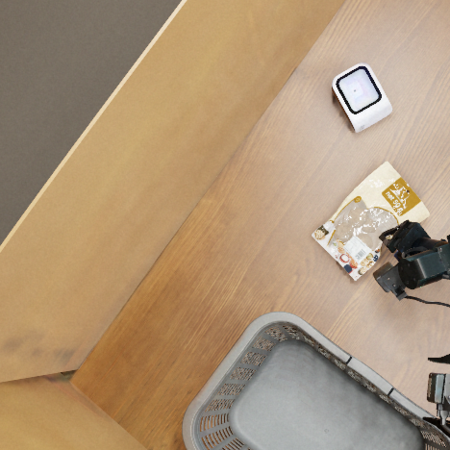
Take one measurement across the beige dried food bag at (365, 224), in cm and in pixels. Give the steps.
Real size ≈ 21.4 cm
Edge pixels: (331, 255), (409, 186)
Apparent size = √((409 − 331)² + (255 − 186)²) = 104 px
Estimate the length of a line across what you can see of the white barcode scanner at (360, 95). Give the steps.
Real size ≈ 9.2 cm
Edge pixels: (341, 107), (380, 85)
Apparent size = √((380 − 341)² + (107 − 85)²) = 45 px
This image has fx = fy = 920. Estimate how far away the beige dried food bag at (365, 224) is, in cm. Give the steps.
Depth = focal length × real size ÷ apparent size = 920 × 21.4 ÷ 104 = 189.3 cm
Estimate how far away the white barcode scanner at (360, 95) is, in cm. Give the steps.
Depth = focal length × real size ÷ apparent size = 920 × 9.2 ÷ 45 = 188.1 cm
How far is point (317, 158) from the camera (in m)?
1.938
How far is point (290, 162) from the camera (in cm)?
194.1
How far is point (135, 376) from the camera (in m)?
1.884
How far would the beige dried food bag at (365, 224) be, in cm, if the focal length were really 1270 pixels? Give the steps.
Depth = focal length × real size ÷ apparent size = 1270 × 21.4 ÷ 104 = 261.3 cm
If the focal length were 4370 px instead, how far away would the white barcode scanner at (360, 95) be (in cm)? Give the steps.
Depth = focal length × real size ÷ apparent size = 4370 × 9.2 ÷ 45 = 893.4 cm
